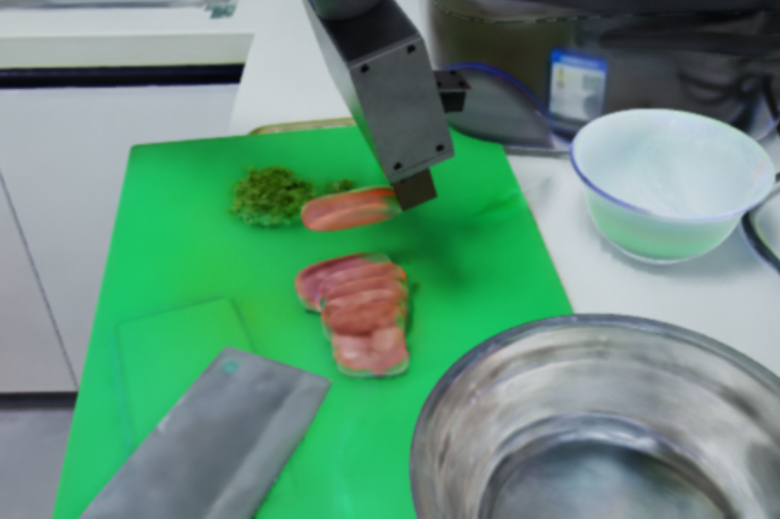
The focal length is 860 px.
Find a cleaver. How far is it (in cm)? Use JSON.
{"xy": [217, 422], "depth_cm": 54.0}
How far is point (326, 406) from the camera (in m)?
0.552
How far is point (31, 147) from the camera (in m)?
1.166
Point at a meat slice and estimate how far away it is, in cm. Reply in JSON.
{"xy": [356, 365], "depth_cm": 57.1}
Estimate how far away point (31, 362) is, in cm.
142.9
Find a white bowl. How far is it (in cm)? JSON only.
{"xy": [646, 156], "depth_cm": 71.5}
